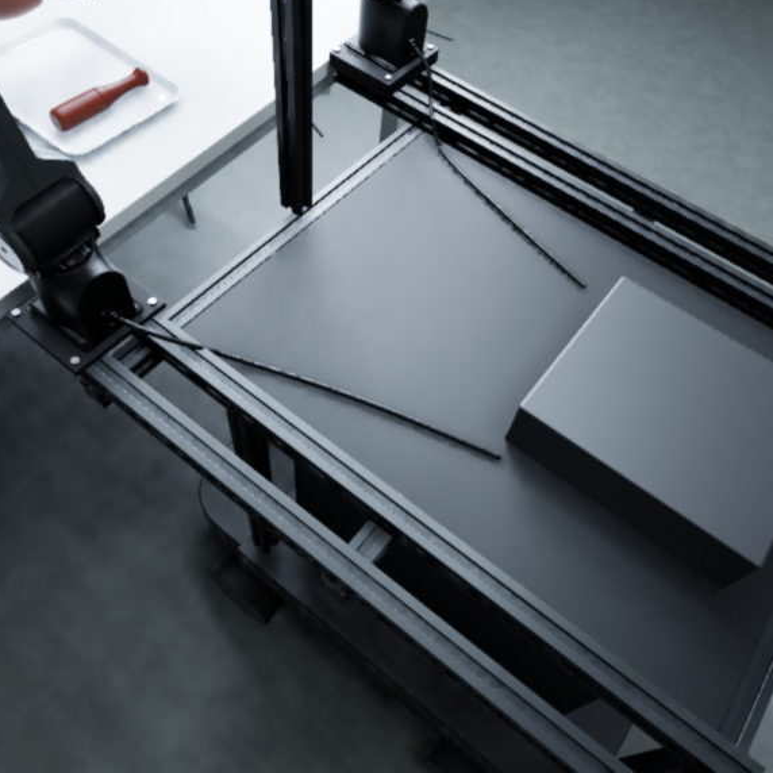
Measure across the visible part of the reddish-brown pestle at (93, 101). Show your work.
True size ≈ 14.5 cm
Opposite edges: (52, 124), (147, 73)
Apparent size = √((147 − 52)² + (124 − 73)²) = 108 px
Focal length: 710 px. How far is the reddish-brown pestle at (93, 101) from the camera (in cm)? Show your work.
Depth = focal length × true size / apparent size = 710 × 14.5 / 108 = 95.3 cm
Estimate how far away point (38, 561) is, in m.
1.36
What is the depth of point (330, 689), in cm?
128.4
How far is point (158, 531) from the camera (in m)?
1.41
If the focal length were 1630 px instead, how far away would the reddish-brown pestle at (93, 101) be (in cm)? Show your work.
Depth = focal length × true size / apparent size = 1630 × 14.5 / 108 = 218.8 cm
